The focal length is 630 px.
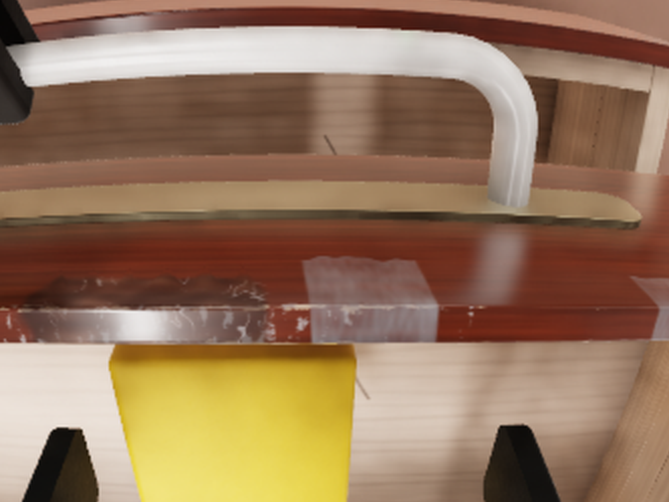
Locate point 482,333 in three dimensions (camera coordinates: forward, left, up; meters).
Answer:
(0.099, -0.024, -0.013)

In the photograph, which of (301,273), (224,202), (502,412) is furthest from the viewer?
(502,412)

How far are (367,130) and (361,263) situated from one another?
0.156 m

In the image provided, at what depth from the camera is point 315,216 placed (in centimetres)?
12.4

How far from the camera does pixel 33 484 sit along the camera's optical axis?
9.9 cm

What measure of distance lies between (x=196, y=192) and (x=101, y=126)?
139 mm

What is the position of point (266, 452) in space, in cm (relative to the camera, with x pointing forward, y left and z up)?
(12.7, 1.4, -4.3)

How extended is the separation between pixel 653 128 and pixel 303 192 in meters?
0.127

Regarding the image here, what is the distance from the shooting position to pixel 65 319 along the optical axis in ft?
0.304

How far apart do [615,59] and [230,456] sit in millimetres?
158

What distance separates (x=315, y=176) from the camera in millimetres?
148

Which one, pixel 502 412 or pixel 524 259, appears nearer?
pixel 524 259

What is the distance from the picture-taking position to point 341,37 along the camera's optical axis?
0.115 metres

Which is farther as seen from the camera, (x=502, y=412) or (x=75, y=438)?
(x=502, y=412)

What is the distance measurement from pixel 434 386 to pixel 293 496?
6.6 centimetres

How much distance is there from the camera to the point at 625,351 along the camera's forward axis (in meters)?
0.184

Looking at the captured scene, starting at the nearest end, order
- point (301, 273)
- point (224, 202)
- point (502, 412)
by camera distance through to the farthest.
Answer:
point (301, 273)
point (224, 202)
point (502, 412)

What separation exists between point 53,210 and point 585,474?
19.8 centimetres

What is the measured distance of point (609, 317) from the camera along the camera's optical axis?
10.0cm

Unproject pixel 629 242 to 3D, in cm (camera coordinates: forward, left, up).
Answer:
(12.3, -6.3, 0.3)

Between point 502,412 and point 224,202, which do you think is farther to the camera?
point 502,412

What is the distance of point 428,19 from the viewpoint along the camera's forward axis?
0.162 metres

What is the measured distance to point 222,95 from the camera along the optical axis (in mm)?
245
